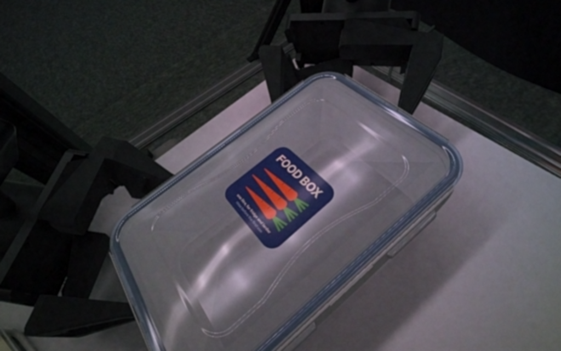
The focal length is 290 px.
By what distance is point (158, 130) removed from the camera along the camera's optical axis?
1.203 m

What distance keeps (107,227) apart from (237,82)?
3.587ft

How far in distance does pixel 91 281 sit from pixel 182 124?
1.081 m

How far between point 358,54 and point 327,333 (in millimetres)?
206

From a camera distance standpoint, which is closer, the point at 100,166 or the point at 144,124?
the point at 100,166

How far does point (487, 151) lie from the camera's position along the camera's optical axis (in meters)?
0.249

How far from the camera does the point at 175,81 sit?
1.382m

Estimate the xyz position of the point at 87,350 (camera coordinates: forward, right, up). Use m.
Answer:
(0.224, -0.149, -0.135)

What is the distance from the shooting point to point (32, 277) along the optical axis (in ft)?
0.611

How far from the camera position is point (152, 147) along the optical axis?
1.189m

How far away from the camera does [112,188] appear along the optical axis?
0.845ft

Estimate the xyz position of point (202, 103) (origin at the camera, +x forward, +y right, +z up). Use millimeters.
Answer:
(1240, -331, 308)

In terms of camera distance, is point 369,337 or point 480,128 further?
point 480,128

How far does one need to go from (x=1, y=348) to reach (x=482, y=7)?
1407 mm

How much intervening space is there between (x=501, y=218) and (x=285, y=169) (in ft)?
0.567

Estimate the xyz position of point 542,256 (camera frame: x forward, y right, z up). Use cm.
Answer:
(20.2, 18.2, -5.6)

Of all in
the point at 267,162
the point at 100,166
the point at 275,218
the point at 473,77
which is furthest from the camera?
the point at 473,77

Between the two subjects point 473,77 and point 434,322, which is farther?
point 473,77

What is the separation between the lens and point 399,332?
19.4 centimetres

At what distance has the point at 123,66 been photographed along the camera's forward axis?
1.528 metres

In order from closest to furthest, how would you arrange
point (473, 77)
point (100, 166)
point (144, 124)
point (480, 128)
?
1. point (100, 166)
2. point (480, 128)
3. point (473, 77)
4. point (144, 124)

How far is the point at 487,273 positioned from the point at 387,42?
0.581 feet

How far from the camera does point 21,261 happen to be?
0.573ft
